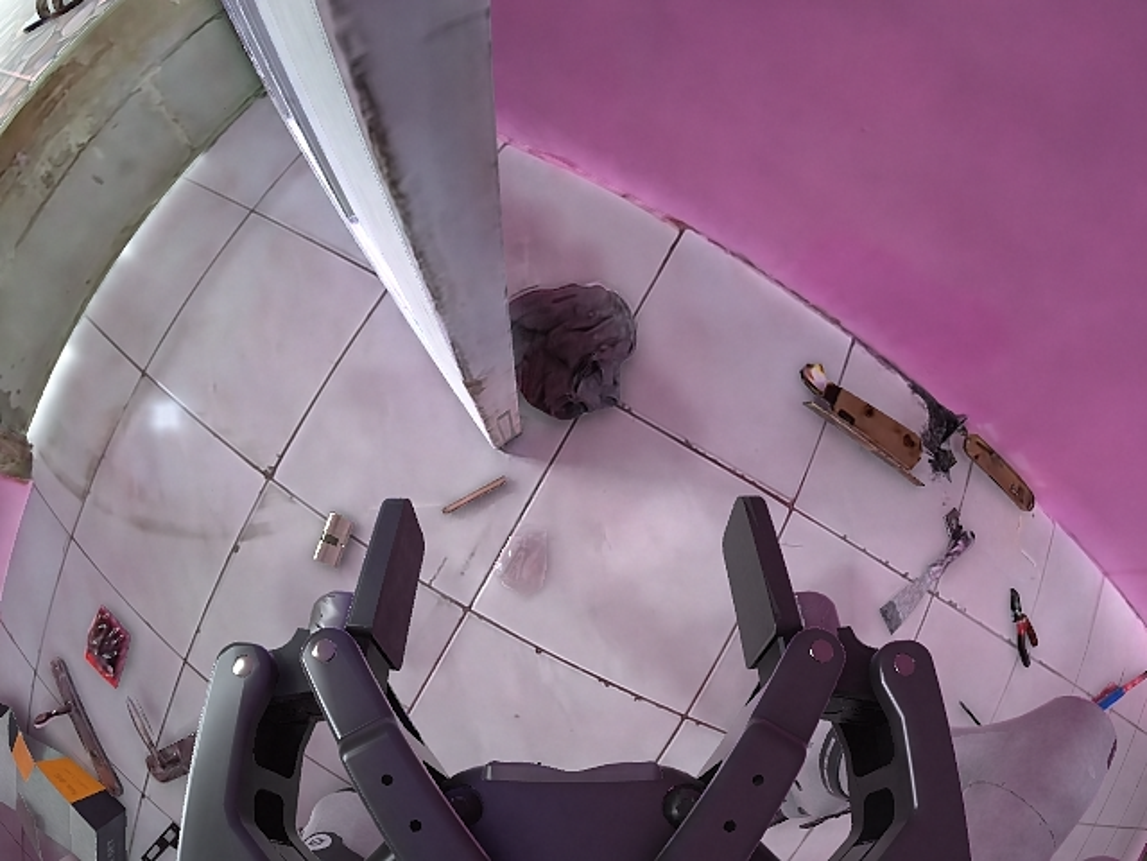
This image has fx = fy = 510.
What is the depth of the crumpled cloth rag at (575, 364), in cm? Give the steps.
Physical span ≈ 16.8 cm
Opposite edges: (568, 283), (581, 416)
Span in the image = √((581 - 568)² + (416 - 283)²) = 134 px
Distance = focal length · physical span / span in the image = 510 · 16.8 / 134 = 63.9 cm
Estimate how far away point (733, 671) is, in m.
0.568
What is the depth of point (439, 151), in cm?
12.2
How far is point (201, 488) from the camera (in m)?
0.550
